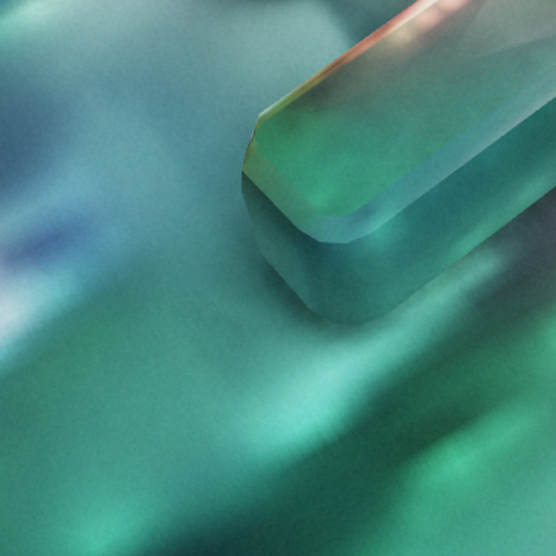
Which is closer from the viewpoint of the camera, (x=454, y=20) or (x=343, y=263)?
(x=343, y=263)

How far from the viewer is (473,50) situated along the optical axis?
27.0cm

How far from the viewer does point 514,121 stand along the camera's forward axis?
0.260 metres

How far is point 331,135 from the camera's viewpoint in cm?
26.4

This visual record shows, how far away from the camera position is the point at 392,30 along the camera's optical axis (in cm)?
27.7

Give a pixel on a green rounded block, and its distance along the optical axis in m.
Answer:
(522, 115), 0.261 m

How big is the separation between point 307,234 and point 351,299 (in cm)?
2.4

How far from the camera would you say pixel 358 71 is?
10.70 inches

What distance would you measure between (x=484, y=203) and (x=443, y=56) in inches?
1.42

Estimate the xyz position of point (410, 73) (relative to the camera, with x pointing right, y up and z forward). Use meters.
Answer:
(0.031, 0.048, 0.269)

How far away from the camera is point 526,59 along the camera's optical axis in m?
0.266

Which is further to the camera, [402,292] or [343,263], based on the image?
[402,292]

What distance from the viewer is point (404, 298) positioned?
28.0 centimetres

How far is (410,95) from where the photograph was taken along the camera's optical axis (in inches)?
10.47

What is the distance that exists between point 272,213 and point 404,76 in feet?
0.150

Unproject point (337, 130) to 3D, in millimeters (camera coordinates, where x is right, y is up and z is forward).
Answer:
(14, 34, 264)
